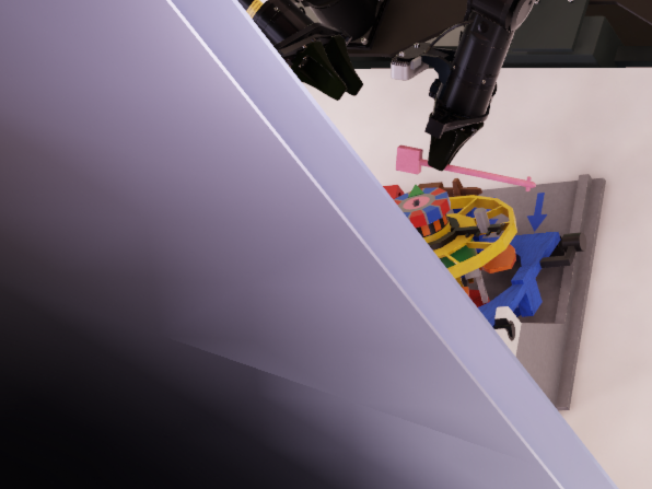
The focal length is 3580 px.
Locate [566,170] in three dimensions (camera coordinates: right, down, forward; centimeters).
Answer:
(31.2, -9.7, 465.0)

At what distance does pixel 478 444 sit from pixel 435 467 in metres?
0.081

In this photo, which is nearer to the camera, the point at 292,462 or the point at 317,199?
the point at 317,199

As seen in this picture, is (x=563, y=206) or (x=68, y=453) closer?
(x=68, y=453)

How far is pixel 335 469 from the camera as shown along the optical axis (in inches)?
122.44

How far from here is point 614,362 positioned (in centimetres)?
445.2

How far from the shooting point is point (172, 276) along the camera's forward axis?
2.860 meters

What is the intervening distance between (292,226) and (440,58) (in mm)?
1539

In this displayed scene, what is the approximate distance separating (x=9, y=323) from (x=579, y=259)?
1616 mm

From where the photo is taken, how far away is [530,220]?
4.620m

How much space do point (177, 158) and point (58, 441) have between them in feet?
2.112

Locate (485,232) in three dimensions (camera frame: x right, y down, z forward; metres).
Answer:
(0.197, -0.015, 4.439)

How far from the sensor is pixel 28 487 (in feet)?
11.090

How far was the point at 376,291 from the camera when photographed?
9.082 feet

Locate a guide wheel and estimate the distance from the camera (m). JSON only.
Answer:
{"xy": [469, 266], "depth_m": 4.388}

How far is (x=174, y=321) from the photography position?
293.6 centimetres

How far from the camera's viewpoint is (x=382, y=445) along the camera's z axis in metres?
3.031
